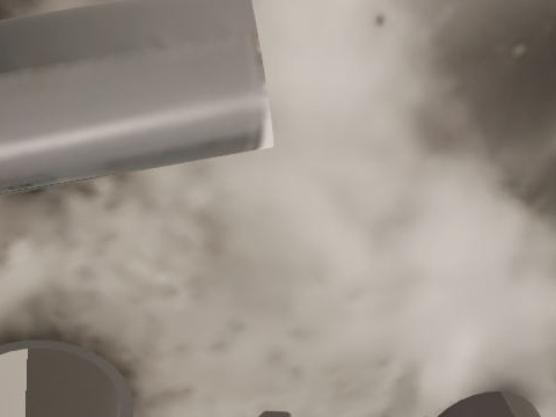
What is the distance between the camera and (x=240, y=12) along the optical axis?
9.5 centimetres

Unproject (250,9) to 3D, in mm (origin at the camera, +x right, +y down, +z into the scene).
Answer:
(-4, -26, 95)

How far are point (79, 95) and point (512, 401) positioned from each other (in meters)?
0.118

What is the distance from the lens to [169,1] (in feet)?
0.319

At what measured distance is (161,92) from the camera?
93 millimetres

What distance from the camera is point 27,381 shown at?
0.468 ft

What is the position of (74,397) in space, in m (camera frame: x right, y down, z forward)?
(-0.040, 0.037, 0.145)

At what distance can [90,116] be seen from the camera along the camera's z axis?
0.093 m

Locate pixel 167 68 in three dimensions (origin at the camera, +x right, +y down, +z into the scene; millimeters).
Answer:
(-14, -18, 93)

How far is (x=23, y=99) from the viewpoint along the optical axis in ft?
0.302

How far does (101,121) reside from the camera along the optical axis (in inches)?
3.69

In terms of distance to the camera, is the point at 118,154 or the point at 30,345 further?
the point at 30,345

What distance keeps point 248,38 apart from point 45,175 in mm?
33

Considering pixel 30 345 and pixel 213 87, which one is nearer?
pixel 213 87

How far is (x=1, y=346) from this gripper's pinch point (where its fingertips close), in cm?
7.1

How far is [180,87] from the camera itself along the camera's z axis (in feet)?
0.306

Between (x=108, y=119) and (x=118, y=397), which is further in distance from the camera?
(x=118, y=397)

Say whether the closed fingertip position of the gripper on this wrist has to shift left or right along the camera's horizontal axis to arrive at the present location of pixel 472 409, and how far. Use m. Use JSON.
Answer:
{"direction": "right", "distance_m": 0.032}

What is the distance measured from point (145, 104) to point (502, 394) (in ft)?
0.363

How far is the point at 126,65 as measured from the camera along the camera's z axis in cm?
9.3

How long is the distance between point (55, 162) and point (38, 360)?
0.059m

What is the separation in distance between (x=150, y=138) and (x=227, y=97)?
0.012 metres

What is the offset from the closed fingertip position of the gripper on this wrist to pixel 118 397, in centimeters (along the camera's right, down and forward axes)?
(-4.0, -0.1, 2.6)
